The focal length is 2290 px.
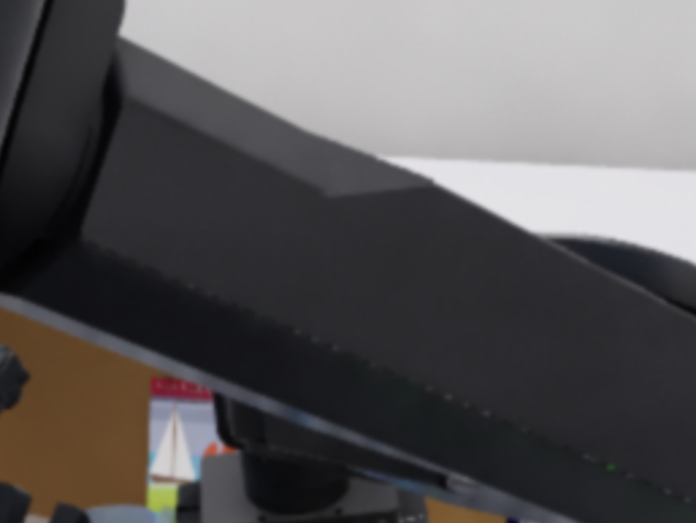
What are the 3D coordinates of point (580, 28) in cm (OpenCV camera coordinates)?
(16.7, -16.7, 165.2)

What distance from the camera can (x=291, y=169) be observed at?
2.325 ft

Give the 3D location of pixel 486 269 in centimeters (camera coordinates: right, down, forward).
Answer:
(4.6, 0.3, 76.4)

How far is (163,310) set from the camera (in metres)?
0.689

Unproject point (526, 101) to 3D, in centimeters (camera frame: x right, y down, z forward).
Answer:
(13.2, -11.8, 169.7)

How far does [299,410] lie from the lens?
74.5 cm

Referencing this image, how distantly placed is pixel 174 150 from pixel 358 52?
1119 millimetres

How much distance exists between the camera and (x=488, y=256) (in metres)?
0.764

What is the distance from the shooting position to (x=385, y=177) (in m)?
0.736

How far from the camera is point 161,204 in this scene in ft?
2.209

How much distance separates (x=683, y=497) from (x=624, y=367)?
6.2cm

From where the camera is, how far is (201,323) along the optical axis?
69.9 centimetres

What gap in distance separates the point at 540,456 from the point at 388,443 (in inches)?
2.40

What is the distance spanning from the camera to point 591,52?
165.1 cm

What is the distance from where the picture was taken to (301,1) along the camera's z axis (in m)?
1.808

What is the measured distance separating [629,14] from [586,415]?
0.859 meters
